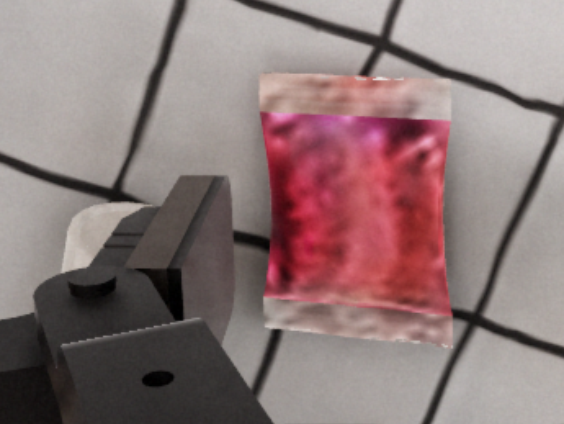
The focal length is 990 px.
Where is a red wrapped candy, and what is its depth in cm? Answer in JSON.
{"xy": [334, 149], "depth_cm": 18.4}
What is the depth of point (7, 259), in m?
0.199
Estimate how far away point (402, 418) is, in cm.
21.1
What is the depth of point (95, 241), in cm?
17.2
